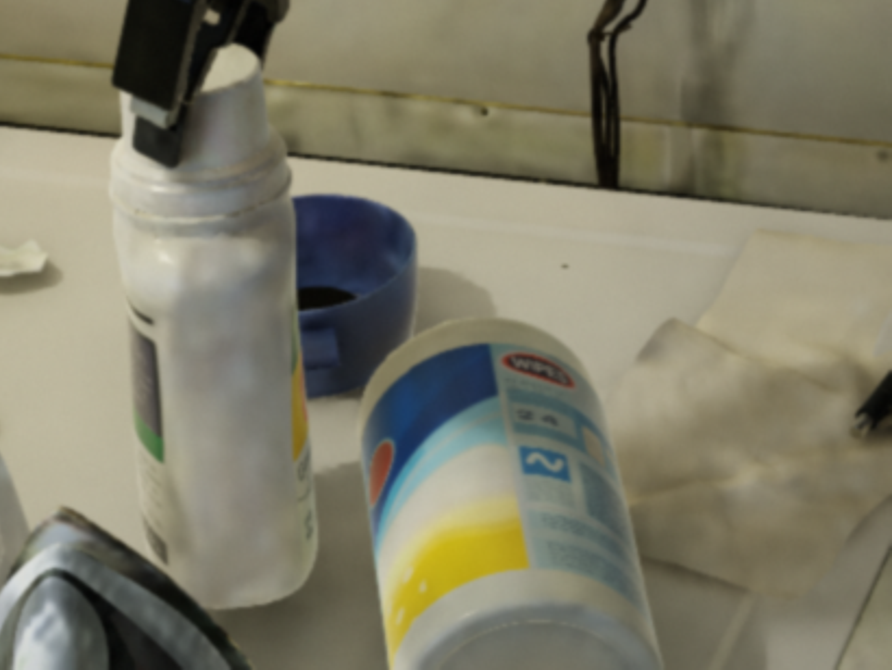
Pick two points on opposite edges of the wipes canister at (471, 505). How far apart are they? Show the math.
Physical size: about 10.5 cm
Endpoints: (370, 520), (621, 485)
Apparent size = sqrt((621 - 370)^2 + (520 - 485)^2) = 253 px
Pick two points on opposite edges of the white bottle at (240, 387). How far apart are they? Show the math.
Physical size: about 7.2 cm
Endpoints: (132, 397), (304, 382)
Apparent size = sqrt((304 - 132)^2 + (397 - 382)^2) = 173 px
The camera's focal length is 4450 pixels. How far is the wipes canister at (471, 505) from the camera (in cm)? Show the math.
Depth = focal length * physical size / apparent size = 4450 * 10.5 / 253 = 184.7 cm
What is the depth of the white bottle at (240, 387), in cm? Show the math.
Depth = focal length * physical size / apparent size = 4450 * 7.2 / 173 = 185.2 cm
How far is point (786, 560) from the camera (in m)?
1.912
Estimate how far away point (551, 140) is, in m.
2.318
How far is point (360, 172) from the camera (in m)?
2.228
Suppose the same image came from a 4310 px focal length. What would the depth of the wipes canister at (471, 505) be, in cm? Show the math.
Depth = focal length * physical size / apparent size = 4310 * 10.5 / 253 = 178.9 cm
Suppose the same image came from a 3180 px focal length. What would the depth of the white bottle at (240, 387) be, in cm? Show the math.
Depth = focal length * physical size / apparent size = 3180 * 7.2 / 173 = 132.3 cm
